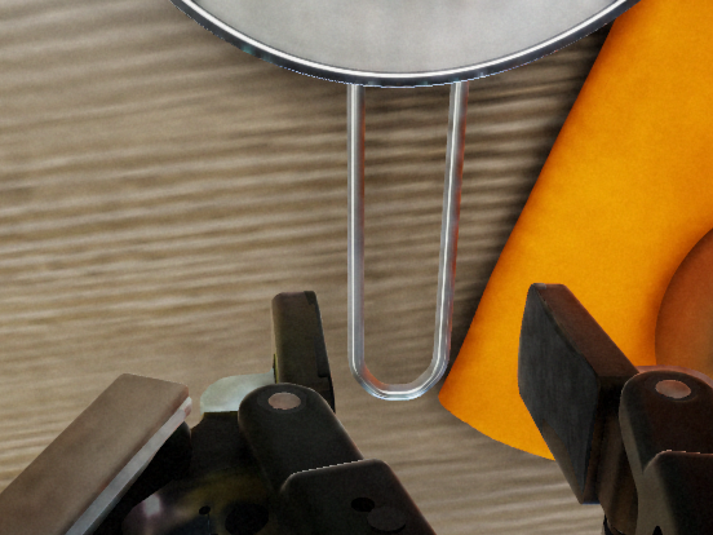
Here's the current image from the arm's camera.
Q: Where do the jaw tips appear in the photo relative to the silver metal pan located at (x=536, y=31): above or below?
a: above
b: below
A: b
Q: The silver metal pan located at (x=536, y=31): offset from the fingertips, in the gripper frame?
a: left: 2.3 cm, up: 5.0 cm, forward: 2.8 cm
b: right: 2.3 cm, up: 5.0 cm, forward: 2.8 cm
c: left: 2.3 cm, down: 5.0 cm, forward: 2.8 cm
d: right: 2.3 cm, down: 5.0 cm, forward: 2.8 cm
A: b
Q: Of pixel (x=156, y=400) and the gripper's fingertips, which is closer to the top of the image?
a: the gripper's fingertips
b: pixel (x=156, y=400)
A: a
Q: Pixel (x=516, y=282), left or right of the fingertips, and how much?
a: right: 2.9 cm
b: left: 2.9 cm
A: a
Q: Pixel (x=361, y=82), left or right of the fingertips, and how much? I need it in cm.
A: left: 0.9 cm
